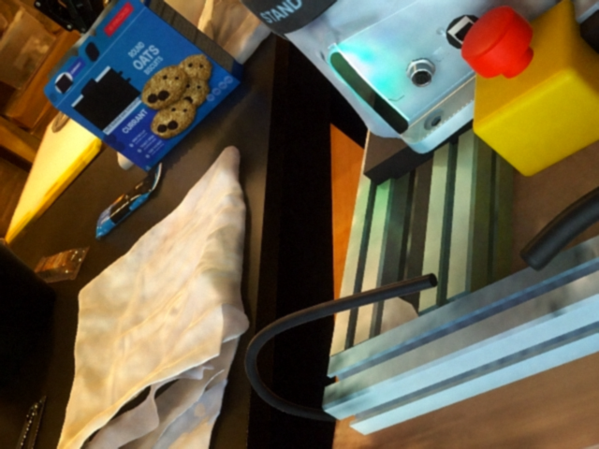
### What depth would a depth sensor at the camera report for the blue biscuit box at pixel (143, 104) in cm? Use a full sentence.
The z-distance from the camera to the blue biscuit box at pixel (143, 104) is 110.4 cm.

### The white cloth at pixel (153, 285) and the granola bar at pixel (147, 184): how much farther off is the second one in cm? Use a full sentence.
From the camera, the granola bar at pixel (147, 184) is more distant than the white cloth at pixel (153, 285) by 20.9 cm.

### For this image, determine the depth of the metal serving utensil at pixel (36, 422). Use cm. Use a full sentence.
The metal serving utensil at pixel (36, 422) lies at roughly 96.7 cm from the camera.

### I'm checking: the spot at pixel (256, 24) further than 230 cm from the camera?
nope

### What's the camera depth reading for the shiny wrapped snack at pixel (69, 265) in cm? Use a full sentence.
The shiny wrapped snack at pixel (69, 265) has a depth from the camera of 117.0 cm.

